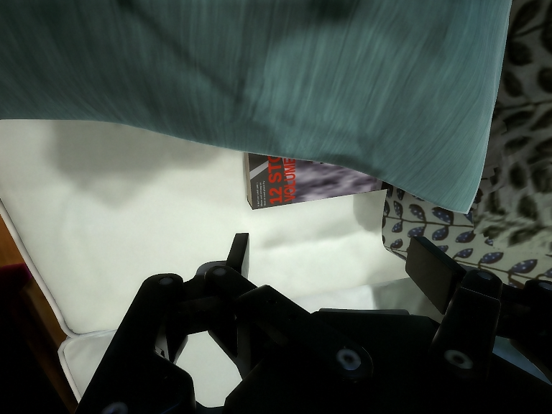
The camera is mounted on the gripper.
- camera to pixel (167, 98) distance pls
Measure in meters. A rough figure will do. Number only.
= 0.14
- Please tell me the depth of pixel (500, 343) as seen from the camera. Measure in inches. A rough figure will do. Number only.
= 13
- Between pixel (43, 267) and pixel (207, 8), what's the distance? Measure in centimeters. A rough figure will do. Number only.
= 34
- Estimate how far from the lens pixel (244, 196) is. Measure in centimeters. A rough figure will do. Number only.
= 31
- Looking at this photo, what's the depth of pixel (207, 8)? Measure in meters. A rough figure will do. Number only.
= 0.11
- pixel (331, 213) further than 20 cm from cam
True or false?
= True.
